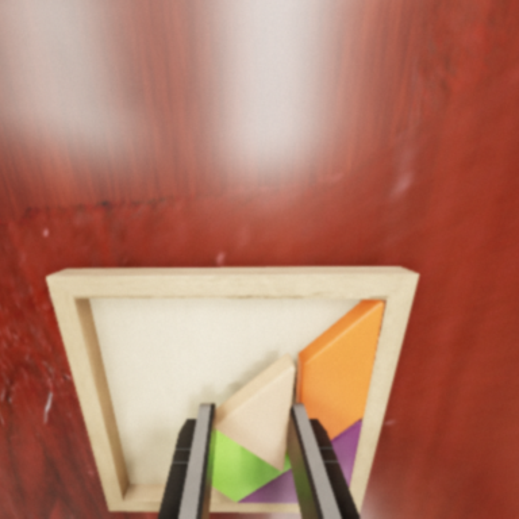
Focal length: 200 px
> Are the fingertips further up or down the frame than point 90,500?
The fingertips are further up in the frame.
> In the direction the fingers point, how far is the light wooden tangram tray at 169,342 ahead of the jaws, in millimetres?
I'd say 26 mm.
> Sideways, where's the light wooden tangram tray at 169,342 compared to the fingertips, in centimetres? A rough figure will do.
Roughly 4 cm left.
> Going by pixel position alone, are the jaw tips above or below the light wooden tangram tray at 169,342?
The jaw tips appear below the light wooden tangram tray at 169,342 in the shot.
